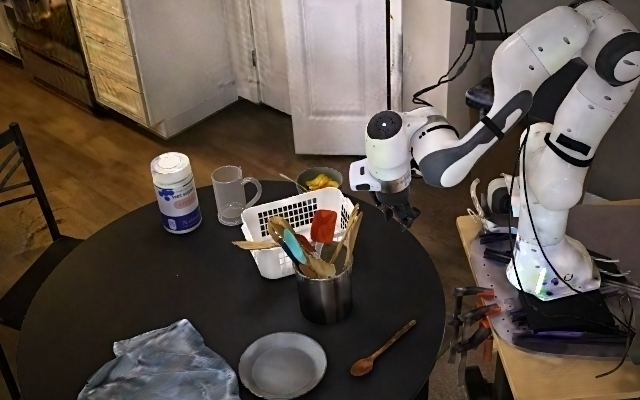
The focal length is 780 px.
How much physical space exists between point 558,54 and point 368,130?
38.6 centimetres

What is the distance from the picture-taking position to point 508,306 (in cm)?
191.9

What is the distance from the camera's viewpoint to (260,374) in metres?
1.782

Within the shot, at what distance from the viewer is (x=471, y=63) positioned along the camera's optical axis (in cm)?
336.9

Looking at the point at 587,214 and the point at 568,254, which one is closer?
the point at 568,254

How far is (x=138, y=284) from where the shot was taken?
81.07 inches

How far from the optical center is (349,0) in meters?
3.342

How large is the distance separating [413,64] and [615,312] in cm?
173.7

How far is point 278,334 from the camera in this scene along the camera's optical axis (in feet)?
6.088

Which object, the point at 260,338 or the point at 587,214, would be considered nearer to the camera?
the point at 260,338

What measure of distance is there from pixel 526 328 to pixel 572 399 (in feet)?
0.680

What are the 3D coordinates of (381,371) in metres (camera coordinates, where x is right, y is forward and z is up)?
(0.139, 1.772, -0.388)

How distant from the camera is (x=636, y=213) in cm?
218.0

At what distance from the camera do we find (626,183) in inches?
125.54

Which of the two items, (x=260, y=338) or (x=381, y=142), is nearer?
(x=381, y=142)

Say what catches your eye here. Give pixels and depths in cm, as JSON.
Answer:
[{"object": "grey plate", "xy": [266, 374], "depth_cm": 178.1}, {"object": "white wipes canister", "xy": [182, 209], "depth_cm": 216.9}, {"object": "black chair", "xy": [11, 317], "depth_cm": 247.2}, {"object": "wooden spatula", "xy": [254, 245], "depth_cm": 194.6}]

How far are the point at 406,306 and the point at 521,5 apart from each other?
5.546 feet

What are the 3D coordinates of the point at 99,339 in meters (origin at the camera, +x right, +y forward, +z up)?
(-0.538, 1.908, -0.340)
